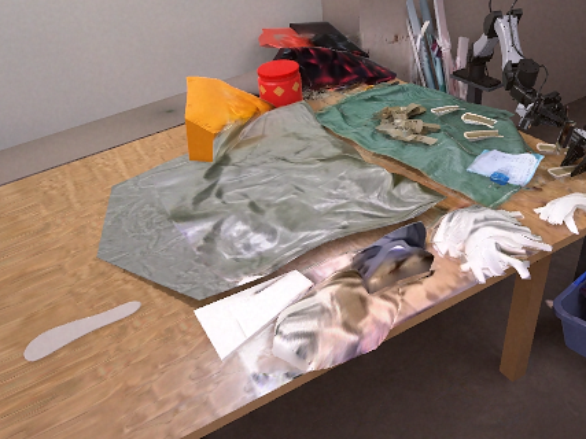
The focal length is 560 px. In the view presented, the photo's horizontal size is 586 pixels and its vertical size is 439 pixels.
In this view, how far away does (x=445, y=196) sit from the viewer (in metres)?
1.611

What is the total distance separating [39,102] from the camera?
2225 mm

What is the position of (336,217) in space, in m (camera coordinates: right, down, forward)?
(0.125, -0.006, 1.610)

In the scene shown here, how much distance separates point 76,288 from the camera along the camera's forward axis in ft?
4.889

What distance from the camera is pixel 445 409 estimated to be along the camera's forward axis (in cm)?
189.6

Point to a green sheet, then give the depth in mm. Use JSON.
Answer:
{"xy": [354, 117], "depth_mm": 2136}

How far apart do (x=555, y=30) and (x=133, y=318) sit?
2.899 meters

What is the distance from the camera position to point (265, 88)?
2.153 metres

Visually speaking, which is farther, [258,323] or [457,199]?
[457,199]

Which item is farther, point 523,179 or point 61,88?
point 61,88

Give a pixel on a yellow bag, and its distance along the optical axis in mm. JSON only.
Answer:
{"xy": [213, 106], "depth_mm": 1956}

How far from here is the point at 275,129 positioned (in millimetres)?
2067

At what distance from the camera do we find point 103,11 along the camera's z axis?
2194 millimetres

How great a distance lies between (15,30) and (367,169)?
4.629ft

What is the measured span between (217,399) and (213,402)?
10mm

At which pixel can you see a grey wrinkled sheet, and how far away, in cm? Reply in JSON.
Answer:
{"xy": [303, 172], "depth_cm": 183.6}

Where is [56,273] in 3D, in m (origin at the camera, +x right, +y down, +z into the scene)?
(-0.658, 0.151, 1.550)

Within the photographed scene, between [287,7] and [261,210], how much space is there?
132.1 centimetres

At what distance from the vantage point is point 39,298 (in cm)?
147.3

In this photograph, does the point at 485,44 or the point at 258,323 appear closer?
the point at 258,323
